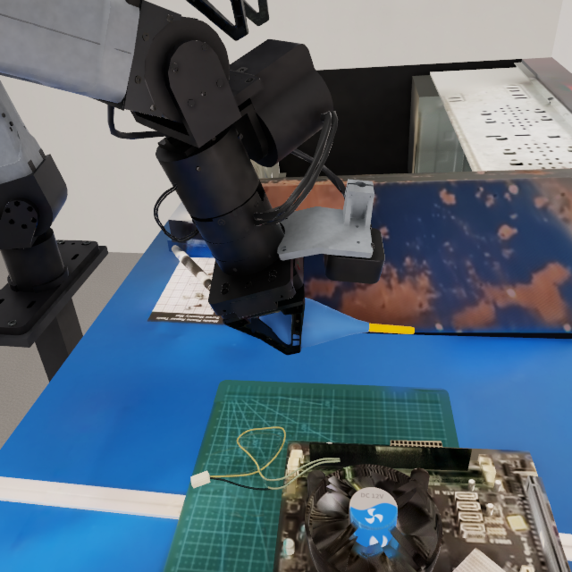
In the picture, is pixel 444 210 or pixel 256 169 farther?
pixel 256 169

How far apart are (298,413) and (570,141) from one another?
1.270ft

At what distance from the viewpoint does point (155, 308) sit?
0.656m

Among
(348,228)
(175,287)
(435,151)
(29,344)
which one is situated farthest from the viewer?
(435,151)

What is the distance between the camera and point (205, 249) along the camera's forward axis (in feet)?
2.481

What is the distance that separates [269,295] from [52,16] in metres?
0.216

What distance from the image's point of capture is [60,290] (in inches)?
26.50

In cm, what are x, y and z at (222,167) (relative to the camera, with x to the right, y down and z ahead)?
(-4.1, -7.7, 36.4)

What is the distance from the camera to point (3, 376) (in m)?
1.671

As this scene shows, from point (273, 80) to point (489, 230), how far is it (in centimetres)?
25.4

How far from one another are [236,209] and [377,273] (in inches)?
4.52

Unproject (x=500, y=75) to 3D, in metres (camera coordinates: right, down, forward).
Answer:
(0.298, -0.293, 0.774)

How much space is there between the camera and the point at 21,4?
257 millimetres

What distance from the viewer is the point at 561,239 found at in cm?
50.9

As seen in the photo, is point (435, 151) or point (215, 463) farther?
point (435, 151)

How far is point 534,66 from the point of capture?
0.757 m

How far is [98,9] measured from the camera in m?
0.275

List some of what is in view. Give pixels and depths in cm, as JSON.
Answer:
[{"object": "blue teardrop-shaped bulb", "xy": [316, 323], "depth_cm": 47.5}, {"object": "precision screwdriver", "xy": [188, 262], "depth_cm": 71.9}]
